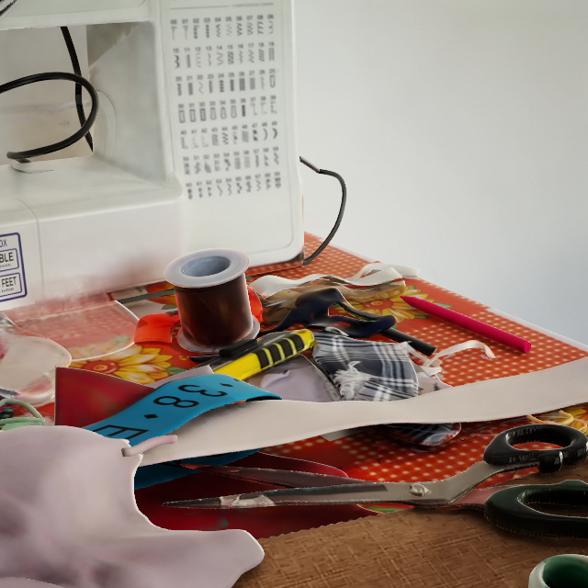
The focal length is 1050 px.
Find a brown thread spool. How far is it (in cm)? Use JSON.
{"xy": [217, 294], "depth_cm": 71.2}
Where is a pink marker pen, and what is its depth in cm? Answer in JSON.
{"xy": [506, 342], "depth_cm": 73.5}
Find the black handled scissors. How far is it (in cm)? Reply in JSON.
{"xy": [496, 500], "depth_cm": 49.8}
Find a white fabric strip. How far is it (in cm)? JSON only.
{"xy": [225, 435], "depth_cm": 54.5}
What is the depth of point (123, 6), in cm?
76.7
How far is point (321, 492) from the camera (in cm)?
50.8
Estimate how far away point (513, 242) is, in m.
1.398
